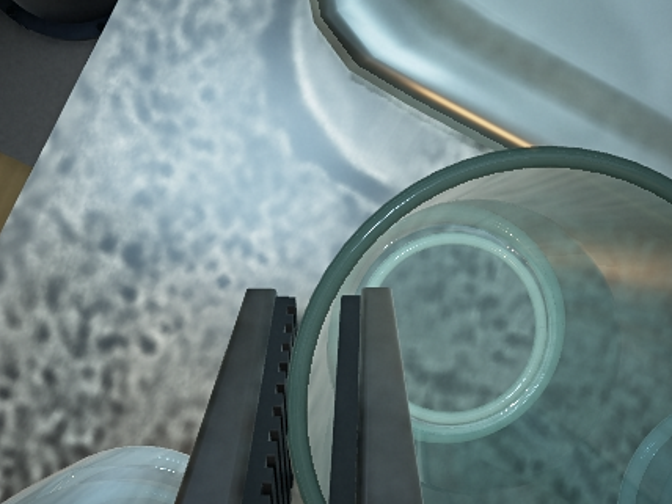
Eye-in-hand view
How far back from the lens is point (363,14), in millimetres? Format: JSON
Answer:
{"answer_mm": 198}
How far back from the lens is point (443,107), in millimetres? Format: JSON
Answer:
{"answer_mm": 201}
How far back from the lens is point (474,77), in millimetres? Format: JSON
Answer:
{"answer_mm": 200}
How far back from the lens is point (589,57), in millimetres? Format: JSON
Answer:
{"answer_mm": 206}
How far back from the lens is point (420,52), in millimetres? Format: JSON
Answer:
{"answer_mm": 199}
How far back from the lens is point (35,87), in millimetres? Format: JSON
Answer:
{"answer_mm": 1009}
